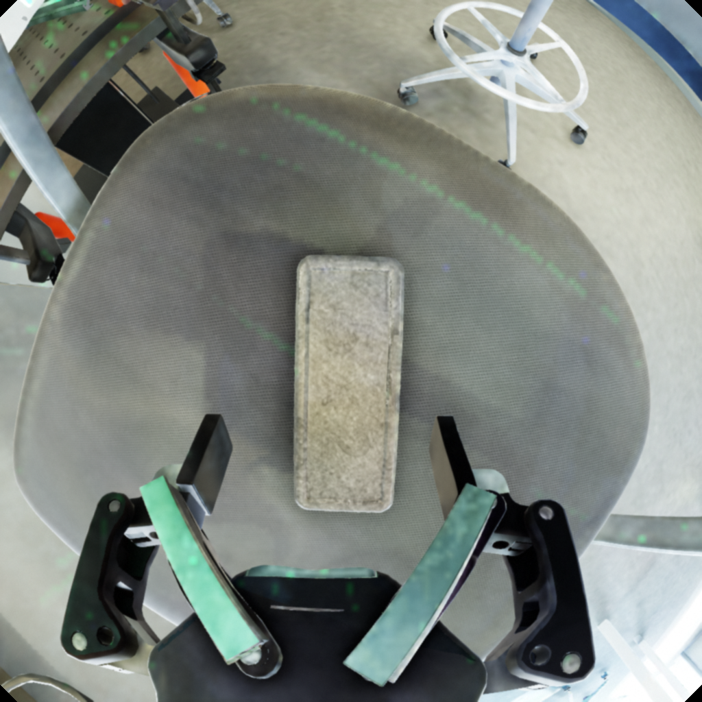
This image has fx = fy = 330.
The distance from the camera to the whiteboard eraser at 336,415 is 157 mm.
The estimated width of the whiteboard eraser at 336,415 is 50 mm.
